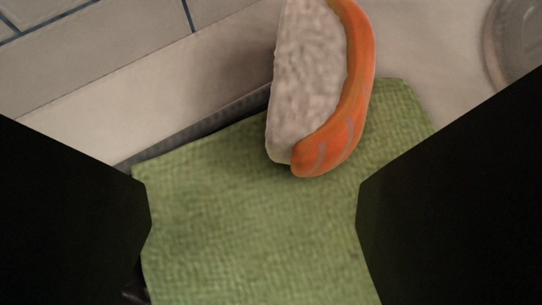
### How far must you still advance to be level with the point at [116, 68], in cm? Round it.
~8 cm

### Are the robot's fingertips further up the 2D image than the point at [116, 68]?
No

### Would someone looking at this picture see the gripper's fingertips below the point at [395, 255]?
No

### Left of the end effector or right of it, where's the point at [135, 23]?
Left

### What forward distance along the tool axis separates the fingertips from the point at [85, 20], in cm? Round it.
~6 cm

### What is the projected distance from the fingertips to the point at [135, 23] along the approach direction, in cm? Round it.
~7 cm

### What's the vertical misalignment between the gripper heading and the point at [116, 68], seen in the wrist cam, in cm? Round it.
Up 1 cm

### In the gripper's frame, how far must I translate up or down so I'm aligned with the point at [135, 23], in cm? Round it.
Up 3 cm

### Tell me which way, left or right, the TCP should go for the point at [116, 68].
Left

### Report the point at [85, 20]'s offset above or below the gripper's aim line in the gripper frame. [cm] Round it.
Up 3 cm

